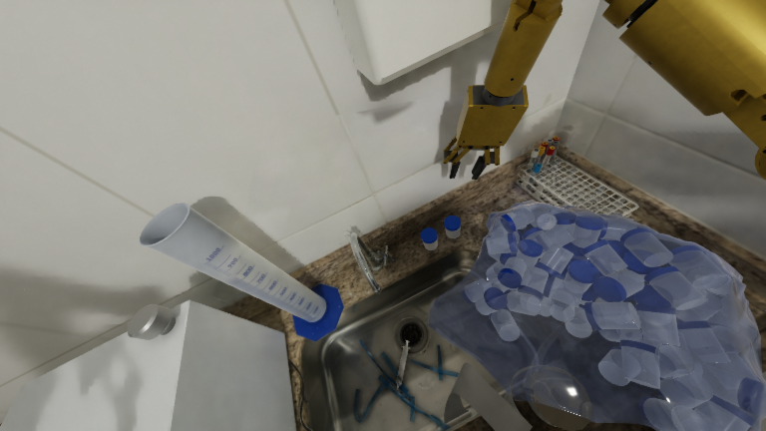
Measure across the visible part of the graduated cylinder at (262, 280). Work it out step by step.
Actual size ≈ 45.8 cm
Edges: (152, 218), (337, 323)
Apparent size = √((337 - 152)² + (323 - 218)²) = 213 px
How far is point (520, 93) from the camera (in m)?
0.343
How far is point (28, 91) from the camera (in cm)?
26.7
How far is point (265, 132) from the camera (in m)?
0.392
